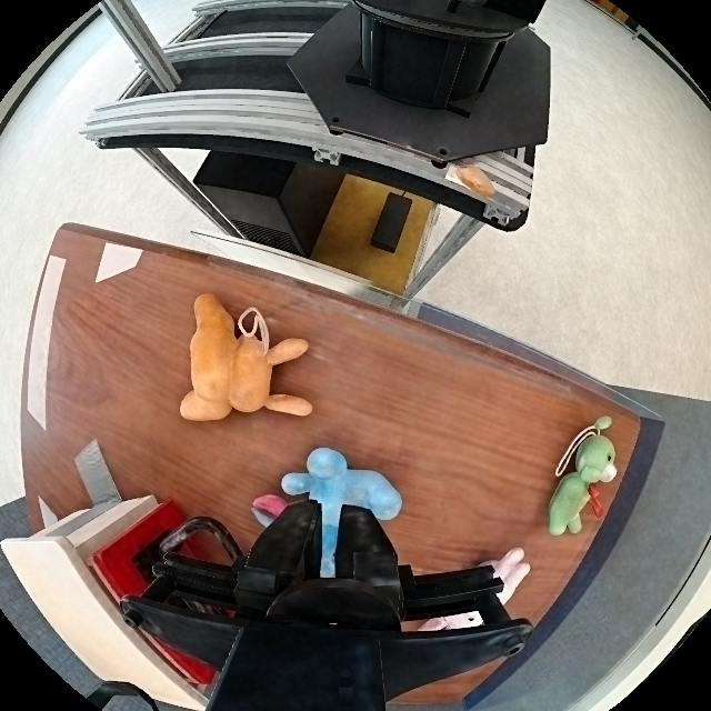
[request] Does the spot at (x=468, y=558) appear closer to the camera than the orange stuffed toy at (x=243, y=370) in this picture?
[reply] no
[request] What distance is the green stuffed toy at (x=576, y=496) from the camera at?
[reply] That's 5.9in.
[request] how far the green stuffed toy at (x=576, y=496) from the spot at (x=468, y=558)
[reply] Roughly 3.5in in a straight line.
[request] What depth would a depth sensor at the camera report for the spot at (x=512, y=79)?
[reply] I'd estimate 5.6in.
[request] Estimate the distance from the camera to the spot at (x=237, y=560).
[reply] 2.6in from the camera.
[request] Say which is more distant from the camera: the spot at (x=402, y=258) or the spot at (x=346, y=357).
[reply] The spot at (x=402, y=258) is further away.
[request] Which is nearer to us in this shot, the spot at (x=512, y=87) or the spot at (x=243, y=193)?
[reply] The spot at (x=512, y=87).
